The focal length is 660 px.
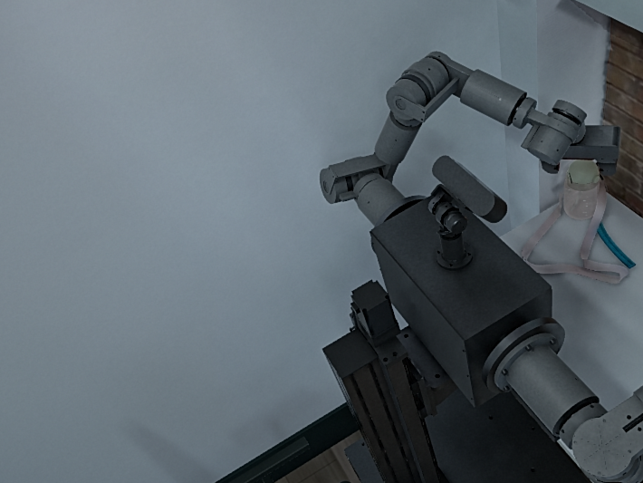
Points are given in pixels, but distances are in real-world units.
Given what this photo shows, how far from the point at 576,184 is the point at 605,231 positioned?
0.16m

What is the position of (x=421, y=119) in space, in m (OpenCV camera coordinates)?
(0.192, -0.234, 1.266)

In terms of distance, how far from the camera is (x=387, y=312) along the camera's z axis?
3.860 ft

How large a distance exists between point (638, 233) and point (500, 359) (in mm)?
915

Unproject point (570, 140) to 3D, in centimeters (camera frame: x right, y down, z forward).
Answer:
(46.1, -18.8, 122.6)

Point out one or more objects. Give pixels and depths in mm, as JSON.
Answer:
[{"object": "translucent pale pink bottle", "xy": [575, 201], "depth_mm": 1817}, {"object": "teal blue strip", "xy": [629, 264], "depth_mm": 1728}, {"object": "pale pink strap", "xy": [603, 197], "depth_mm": 1803}]

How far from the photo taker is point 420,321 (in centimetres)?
130.7

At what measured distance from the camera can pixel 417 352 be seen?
1379 mm

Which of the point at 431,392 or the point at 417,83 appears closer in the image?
the point at 417,83

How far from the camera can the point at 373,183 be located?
146.4 centimetres

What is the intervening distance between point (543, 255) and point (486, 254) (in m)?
0.70

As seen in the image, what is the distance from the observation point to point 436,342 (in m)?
1.28

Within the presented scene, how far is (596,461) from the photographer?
3.140ft

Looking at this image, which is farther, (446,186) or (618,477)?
(446,186)

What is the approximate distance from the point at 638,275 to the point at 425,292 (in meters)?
0.83

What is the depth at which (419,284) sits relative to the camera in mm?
1194

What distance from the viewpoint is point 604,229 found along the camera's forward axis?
1815 millimetres

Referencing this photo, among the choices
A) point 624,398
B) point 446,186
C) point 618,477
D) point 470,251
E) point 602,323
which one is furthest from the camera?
point 602,323
